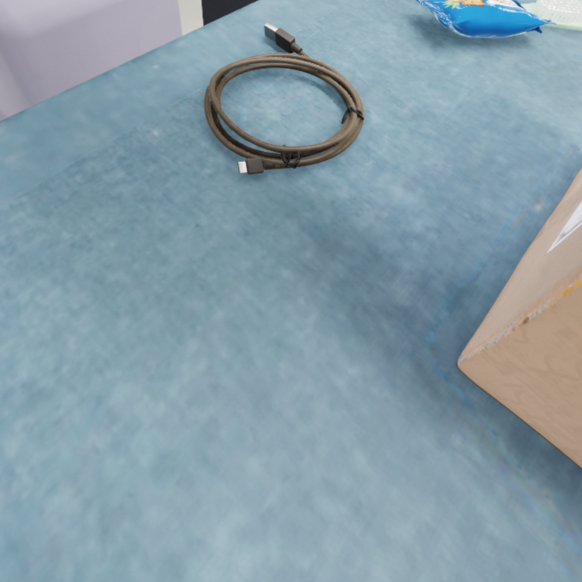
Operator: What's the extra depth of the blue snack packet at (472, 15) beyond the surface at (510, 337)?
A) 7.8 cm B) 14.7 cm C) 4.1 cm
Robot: B)
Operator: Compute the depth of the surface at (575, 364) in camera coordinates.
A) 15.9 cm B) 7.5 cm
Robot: A)
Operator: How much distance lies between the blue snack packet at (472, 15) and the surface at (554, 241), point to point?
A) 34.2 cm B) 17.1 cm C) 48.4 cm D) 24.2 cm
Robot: D)
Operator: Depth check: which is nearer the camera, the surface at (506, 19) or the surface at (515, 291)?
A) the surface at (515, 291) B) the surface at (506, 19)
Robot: A)
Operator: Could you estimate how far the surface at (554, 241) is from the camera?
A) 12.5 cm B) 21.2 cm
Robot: B)
